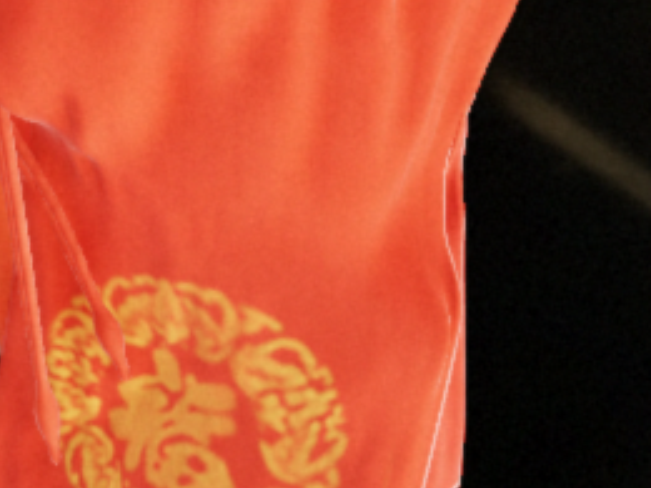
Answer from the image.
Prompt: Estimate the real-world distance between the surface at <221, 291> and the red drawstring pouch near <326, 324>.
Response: That's roughly 1.9 cm.

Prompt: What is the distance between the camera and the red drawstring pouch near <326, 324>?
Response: Its depth is about 13.5 cm.

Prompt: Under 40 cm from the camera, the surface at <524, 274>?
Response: Yes.

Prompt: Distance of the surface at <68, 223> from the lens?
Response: Around 13.0 cm.

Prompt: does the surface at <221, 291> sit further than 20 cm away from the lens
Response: No.

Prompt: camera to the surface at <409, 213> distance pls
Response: About 14.3 cm from the camera.

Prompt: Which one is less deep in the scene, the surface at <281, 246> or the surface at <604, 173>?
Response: That would be the surface at <281, 246>.

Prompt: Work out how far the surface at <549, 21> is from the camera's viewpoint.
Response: 21.2 cm.

